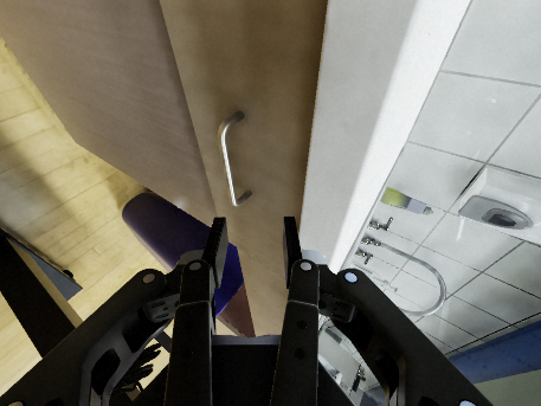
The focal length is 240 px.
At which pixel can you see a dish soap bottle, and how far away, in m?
[388, 193], 0.826 m

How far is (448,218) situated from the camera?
0.82 m

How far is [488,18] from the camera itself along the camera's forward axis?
1.599 feet

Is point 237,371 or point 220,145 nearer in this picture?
point 237,371

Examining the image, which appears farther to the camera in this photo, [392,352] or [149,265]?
[149,265]

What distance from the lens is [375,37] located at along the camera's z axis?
0.336 feet

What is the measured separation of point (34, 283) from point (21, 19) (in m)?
0.51

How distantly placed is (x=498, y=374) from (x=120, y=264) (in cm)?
159.4

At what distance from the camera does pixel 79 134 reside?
580 mm

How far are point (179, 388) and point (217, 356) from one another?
0.01 meters

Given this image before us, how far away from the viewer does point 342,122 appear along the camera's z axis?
0.14 meters

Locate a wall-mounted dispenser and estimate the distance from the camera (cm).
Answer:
(503,214), 61.5 cm

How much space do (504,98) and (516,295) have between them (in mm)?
710

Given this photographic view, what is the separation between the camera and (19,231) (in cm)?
71.4

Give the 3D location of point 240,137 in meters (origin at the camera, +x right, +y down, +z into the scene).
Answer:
(-0.031, -0.066, 0.236)

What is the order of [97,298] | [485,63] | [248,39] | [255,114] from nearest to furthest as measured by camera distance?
[248,39] → [255,114] → [485,63] → [97,298]

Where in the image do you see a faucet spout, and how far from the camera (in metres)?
(430, 266), 0.894 metres

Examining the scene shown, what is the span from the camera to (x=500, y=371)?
94.6 centimetres

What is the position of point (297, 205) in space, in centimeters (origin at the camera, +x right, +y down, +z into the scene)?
(2.7, 0.2, 25.2)

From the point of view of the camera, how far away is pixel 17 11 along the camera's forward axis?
1.160ft
